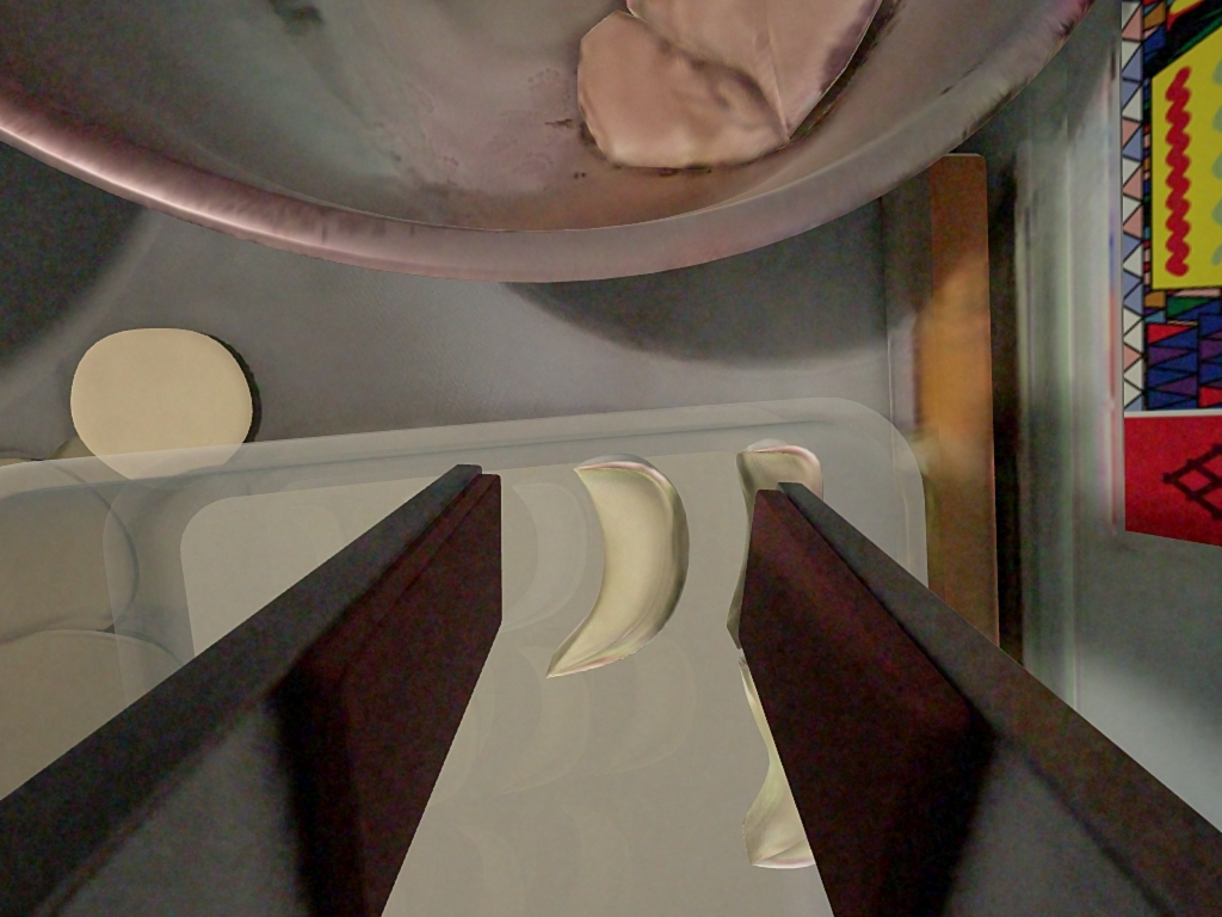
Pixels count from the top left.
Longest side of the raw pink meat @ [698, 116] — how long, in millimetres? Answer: 71 mm
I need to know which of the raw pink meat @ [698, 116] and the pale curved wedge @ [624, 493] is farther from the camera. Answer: the raw pink meat
